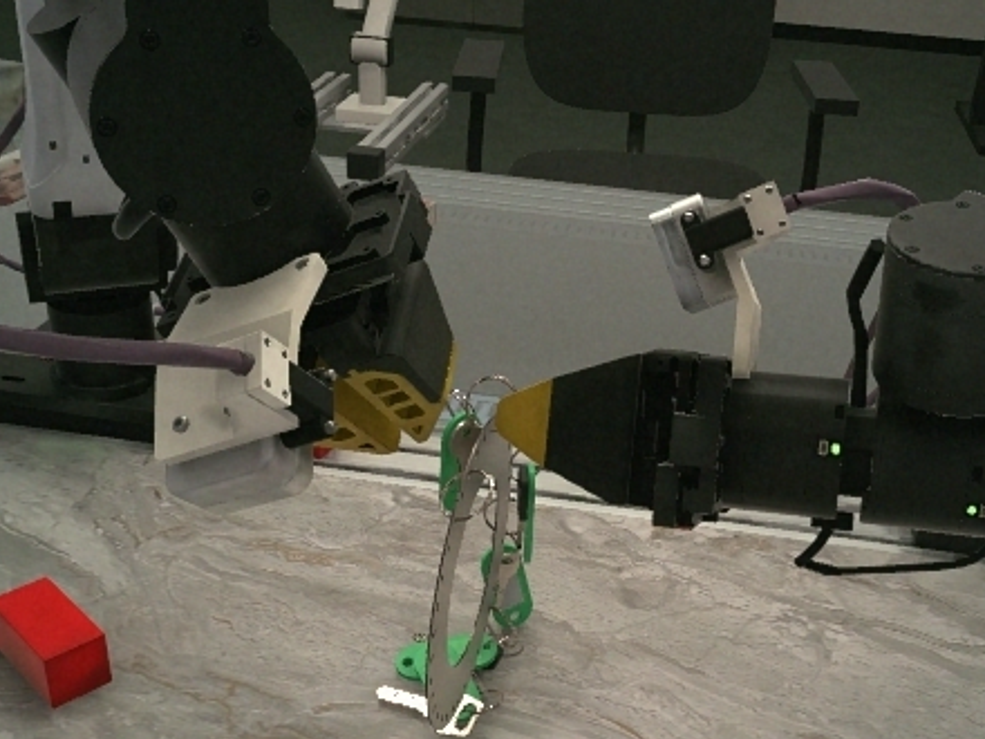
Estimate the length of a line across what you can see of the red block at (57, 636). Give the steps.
Actual size: about 4.2 cm
Endpoints: (19, 671), (83, 613)
Size in pixels = sqrt((83 - 19)^2 + (671 - 613)^2) = 86 px
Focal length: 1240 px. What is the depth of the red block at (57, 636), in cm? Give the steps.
Distance = focal length * actual size / size in pixels = 1240 * 4.2 / 86 = 60.6 cm
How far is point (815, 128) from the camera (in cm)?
214.1
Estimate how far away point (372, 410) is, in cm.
49.3
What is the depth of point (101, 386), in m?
0.779
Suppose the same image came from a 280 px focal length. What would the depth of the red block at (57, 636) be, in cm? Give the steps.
Distance = focal length * actual size / size in pixels = 280 * 4.2 / 86 = 13.7 cm
